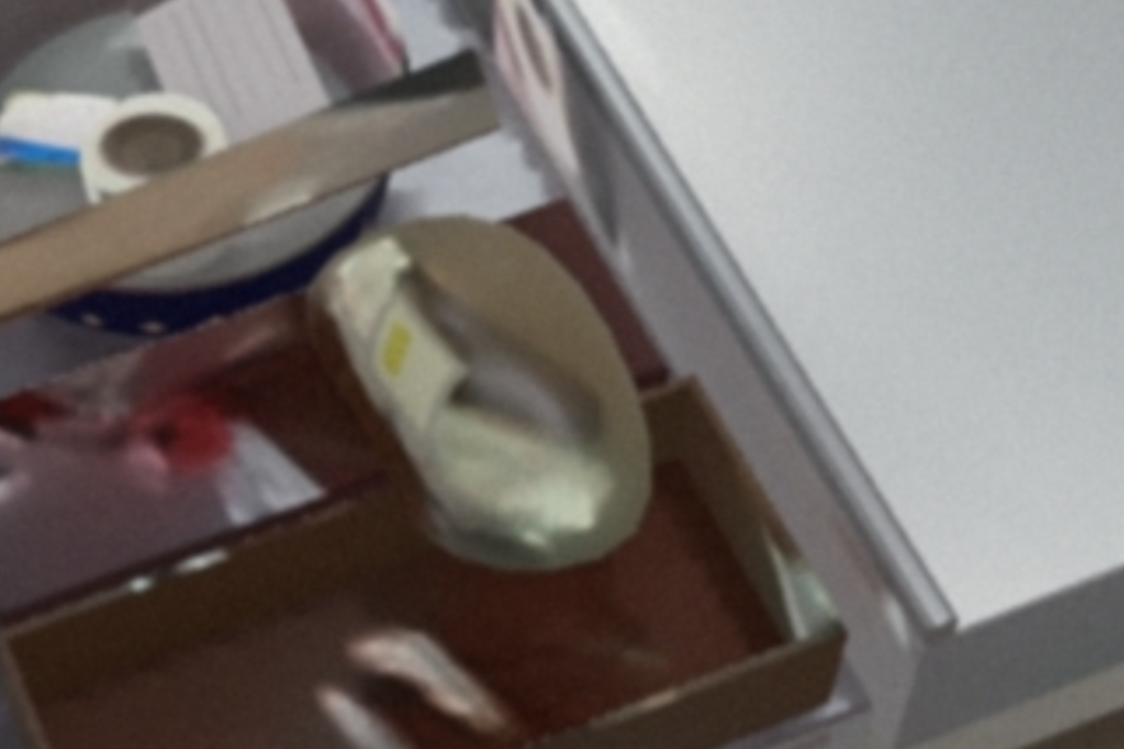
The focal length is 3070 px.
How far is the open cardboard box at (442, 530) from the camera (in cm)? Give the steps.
True size ≈ 28.4 cm
Endpoints: (7, 703), (723, 420)
Size in the image = √((723 - 7)² + (703 - 420)²) = 770 px
Depth = focal length × true size / size in the image = 3070 × 28.4 / 770 = 113.2 cm
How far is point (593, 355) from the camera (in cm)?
111.5
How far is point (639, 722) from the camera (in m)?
1.06
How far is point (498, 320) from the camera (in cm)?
111.4
